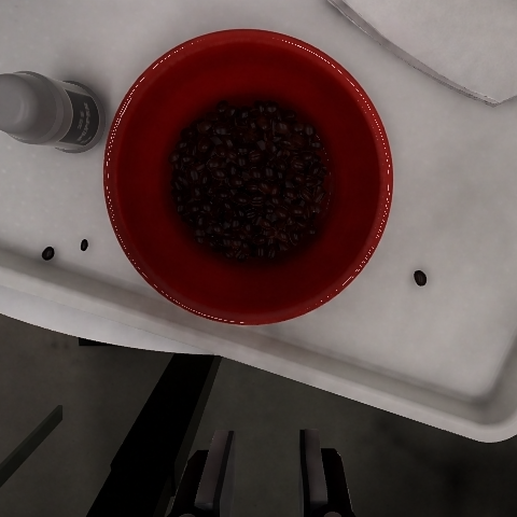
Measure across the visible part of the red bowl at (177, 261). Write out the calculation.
Physical size: about 16.2 cm
Opposite edges: (248, 29), (248, 325)
Size in pixels = 325 - 29 = 296 px
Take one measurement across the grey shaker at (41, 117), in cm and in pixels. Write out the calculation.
Physical size: about 3.7 cm
Opposite edges: (35, 144), (50, 77)
Size in pixels = sqrt((50 - 35)^2 + (144 - 77)^2) = 69 px
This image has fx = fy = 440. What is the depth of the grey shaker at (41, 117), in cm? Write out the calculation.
Distance from the camera = focal length * physical size / size in pixels = 440 * 3.7 / 69 = 23.6 cm
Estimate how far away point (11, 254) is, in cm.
30.2
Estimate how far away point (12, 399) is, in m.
1.134
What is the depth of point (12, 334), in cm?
109.8
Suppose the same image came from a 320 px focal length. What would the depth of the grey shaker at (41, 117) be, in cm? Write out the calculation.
Distance from the camera = focal length * physical size / size in pixels = 320 * 3.7 / 69 = 17.2 cm
